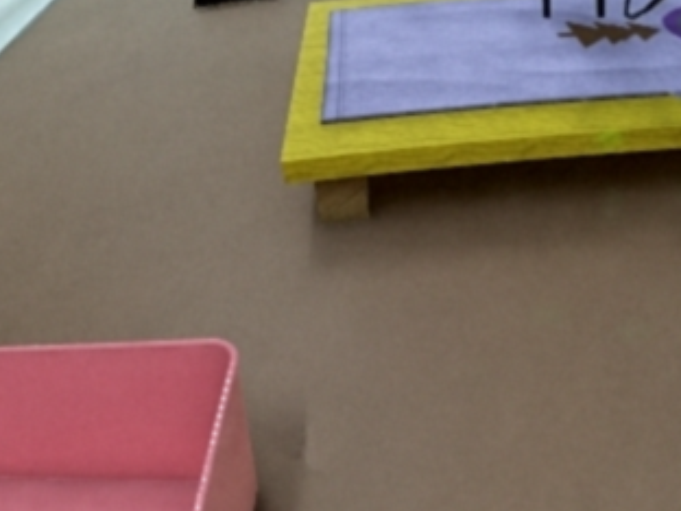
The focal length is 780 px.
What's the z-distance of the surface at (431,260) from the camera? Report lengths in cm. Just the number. 59
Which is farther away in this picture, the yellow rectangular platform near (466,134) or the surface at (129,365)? yellow rectangular platform near (466,134)
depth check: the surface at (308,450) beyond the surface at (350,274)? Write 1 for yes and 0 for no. 0
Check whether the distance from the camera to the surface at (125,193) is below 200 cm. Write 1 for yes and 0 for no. 1
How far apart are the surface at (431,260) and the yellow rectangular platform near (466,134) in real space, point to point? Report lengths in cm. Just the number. 10
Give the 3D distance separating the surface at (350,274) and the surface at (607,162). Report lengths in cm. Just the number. 27
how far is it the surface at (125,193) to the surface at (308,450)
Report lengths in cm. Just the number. 40
